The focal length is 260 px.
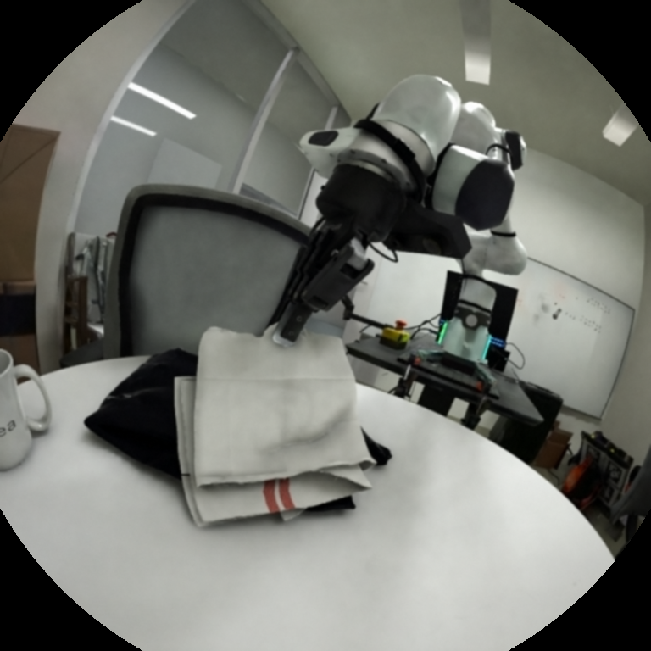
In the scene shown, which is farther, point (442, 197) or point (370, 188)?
point (442, 197)

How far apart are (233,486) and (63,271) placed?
54.90 inches

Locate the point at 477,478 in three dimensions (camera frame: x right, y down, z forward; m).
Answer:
(0.244, 0.246, 0.311)

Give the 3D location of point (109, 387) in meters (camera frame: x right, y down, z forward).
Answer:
(-0.327, 0.095, 0.286)

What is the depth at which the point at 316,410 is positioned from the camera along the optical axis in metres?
0.233

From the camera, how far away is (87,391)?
0.252 meters

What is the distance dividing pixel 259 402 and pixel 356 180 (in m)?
0.207

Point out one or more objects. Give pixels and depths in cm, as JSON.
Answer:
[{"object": "emergency stop button", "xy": [388, 340], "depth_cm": 84.8}, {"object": "white towel", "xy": [280, 422], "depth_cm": 22.0}]

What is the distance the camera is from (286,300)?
0.762ft

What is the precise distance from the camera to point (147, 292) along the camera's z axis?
431mm

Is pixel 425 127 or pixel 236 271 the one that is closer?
pixel 425 127

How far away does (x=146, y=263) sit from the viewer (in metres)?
0.407

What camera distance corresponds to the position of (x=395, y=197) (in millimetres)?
196

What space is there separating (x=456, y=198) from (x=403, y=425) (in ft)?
1.305

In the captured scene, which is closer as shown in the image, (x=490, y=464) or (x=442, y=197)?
(x=442, y=197)

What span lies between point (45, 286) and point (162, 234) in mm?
1097

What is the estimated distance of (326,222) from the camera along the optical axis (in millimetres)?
243

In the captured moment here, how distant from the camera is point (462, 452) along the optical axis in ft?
1.271
